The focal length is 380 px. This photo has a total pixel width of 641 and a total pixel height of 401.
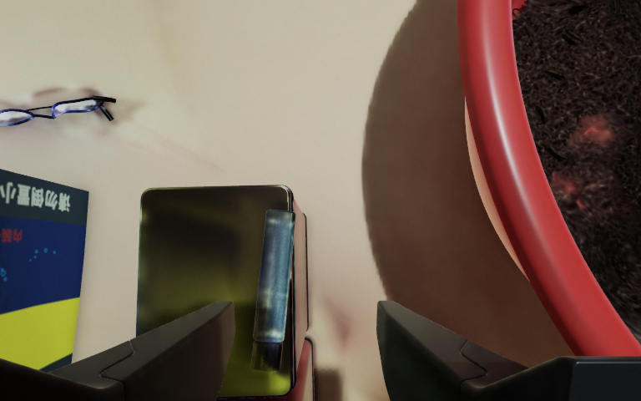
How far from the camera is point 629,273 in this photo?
1.218 feet

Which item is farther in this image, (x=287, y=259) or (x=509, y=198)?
(x=287, y=259)

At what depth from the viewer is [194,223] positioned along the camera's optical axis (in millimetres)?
229

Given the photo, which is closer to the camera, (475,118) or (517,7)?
(475,118)

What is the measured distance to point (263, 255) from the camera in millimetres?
216

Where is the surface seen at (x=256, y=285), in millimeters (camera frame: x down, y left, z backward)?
(50, 38, -224)

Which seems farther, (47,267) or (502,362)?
(47,267)

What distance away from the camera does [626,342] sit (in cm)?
18.5

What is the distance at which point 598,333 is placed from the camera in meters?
0.18

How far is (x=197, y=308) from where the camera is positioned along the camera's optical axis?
0.22 metres

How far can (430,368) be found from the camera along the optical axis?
0.07 metres

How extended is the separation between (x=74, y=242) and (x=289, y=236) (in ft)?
0.98

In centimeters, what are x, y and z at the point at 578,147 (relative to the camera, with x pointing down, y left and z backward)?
(-5.7, -27.6, -40.5)

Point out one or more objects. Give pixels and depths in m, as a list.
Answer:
- large red plastic basin (520, 198): 0.192 m
- eyeglasses (74, 107): 0.411 m
- blue lighter (274, 315): 0.212 m

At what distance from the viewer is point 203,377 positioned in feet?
0.27

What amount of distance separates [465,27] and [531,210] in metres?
0.11

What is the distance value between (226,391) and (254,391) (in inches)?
0.64

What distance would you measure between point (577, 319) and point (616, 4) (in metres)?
0.40
